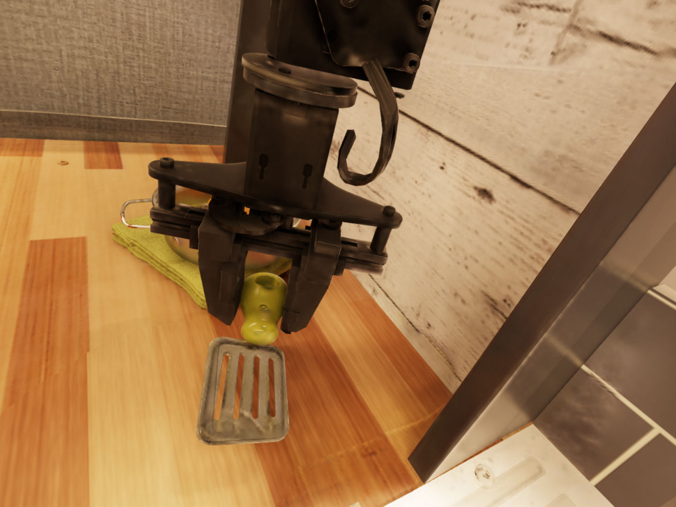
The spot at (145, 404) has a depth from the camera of 0.17 m.
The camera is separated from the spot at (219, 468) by 0.15 m.
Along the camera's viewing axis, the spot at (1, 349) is 0.17 m out.
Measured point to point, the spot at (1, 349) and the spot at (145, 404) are 0.07 m apart.
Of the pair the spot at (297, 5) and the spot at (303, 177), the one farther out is the spot at (303, 177).
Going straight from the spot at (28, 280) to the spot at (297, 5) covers 0.21 m.
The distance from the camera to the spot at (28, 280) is 0.21 m.
